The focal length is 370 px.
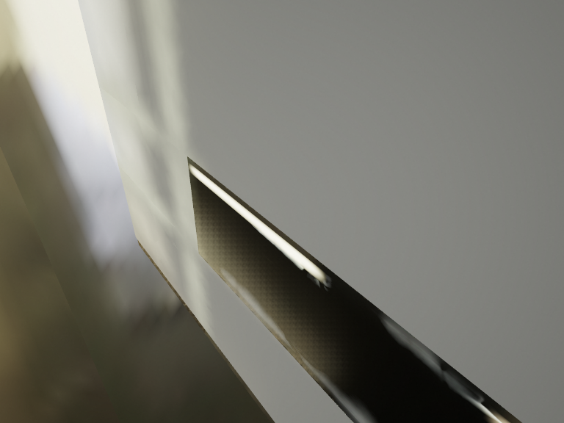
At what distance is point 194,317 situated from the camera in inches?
115.50
